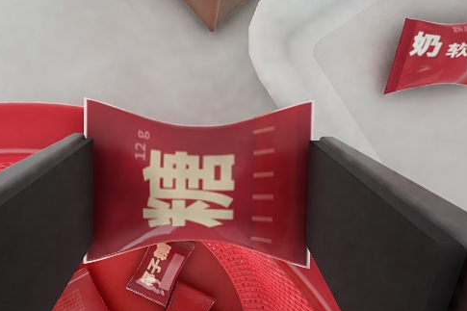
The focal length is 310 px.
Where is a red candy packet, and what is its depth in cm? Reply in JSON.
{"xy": [173, 161], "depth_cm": 7.6}
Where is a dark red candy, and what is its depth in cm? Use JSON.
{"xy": [165, 262], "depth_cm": 22.8}
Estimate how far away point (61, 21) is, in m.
0.240
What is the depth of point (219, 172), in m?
0.076
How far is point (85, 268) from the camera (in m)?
0.233
